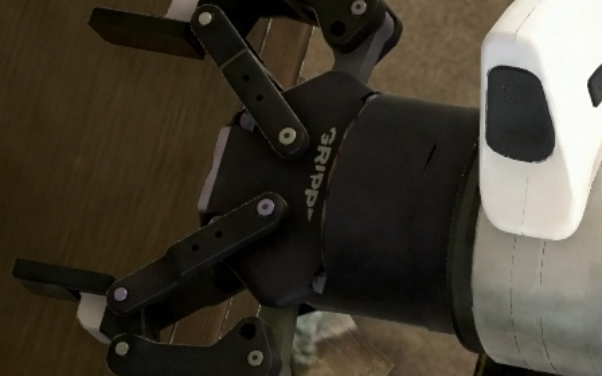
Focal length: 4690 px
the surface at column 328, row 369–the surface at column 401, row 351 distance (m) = 0.07
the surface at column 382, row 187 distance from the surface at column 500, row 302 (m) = 0.06
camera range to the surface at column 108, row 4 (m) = 1.65
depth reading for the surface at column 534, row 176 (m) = 1.47
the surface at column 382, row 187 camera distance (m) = 1.51
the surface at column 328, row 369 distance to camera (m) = 3.03
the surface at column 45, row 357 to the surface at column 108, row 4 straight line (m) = 0.13
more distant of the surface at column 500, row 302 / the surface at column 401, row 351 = surface at column 401, row 351
